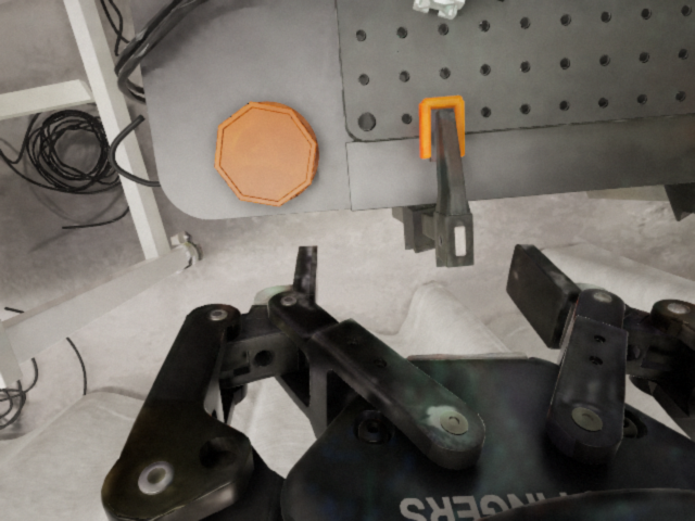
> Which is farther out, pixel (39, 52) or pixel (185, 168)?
pixel (39, 52)
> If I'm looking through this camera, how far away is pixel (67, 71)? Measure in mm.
~1051 millimeters
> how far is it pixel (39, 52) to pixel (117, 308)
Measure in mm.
~673 millimeters
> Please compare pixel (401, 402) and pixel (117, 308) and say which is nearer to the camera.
pixel (401, 402)
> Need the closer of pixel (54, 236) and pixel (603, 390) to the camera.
pixel (603, 390)
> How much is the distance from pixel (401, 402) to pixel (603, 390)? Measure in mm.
~40 millimeters
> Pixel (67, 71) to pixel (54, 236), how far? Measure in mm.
~424 millimeters
